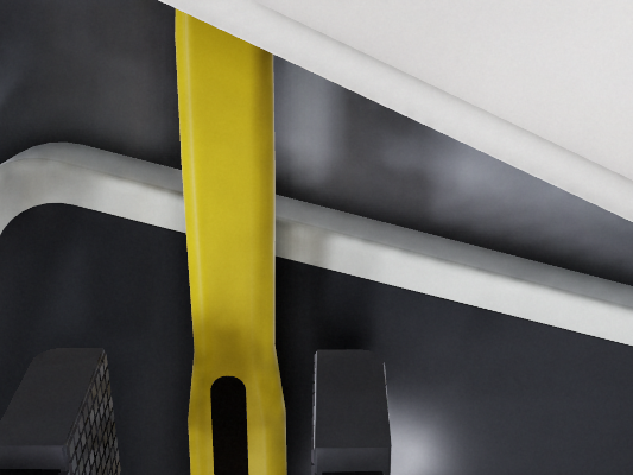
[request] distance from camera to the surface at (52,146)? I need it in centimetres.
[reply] approximately 12.7 cm
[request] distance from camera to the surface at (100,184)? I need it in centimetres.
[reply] approximately 11.9 cm
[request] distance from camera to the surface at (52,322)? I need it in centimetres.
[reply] approximately 12.4 cm
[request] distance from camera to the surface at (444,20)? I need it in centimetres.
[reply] approximately 6.3 cm
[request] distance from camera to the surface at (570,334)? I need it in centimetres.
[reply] approximately 12.3 cm
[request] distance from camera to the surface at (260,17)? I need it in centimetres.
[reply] approximately 6.5 cm
